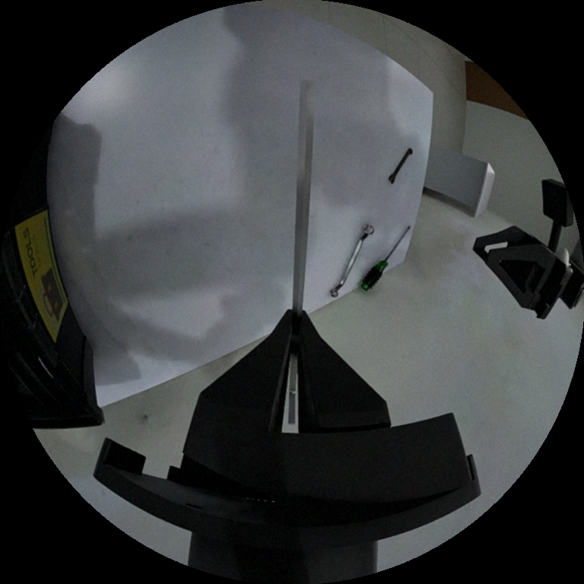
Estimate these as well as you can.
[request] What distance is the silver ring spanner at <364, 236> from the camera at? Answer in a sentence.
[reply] Relative to the camera, the silver ring spanner at <364, 236> sits at a depth of 0.419 m.
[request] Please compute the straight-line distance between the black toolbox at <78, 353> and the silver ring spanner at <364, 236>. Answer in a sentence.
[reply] The silver ring spanner at <364, 236> lies at a distance from the black toolbox at <78, 353> of about 0.563 m.
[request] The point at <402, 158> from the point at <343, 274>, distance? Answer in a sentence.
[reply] The real-world distance between the point at <402, 158> and the point at <343, 274> is approximately 0.330 m.
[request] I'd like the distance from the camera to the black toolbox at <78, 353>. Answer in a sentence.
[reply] From the lens, the black toolbox at <78, 353> is about 0.154 m away.
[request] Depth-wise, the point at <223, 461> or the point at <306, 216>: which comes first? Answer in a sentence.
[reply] The nearer to the camera, of the point at <223, 461> and the point at <306, 216>, is the point at <223, 461>.
